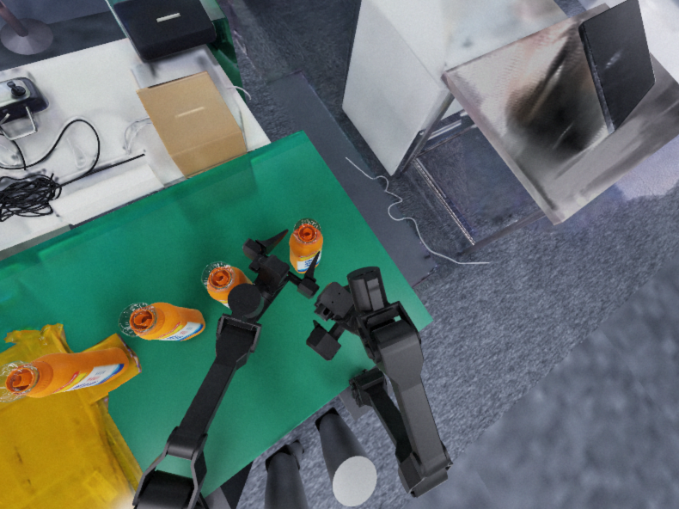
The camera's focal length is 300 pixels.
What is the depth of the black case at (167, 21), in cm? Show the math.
Actual size ≈ 27.5 cm
Edges: (126, 33), (205, 10)
Apparent size = √((205 - 126)² + (33 - 10)²) = 82 px
Depth = focal length × actual size / apparent size = 300 × 27.5 / 82 = 100.6 cm
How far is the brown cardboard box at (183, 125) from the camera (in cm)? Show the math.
Actual size ≈ 21.4 cm
Edges: (160, 138), (225, 103)
Apparent size = √((225 - 160)² + (138 - 103)²) = 74 px
Depth = focal length × actual size / apparent size = 300 × 21.4 / 74 = 86.8 cm
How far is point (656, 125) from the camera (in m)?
1.407
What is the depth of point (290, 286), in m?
0.914
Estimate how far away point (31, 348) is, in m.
0.753
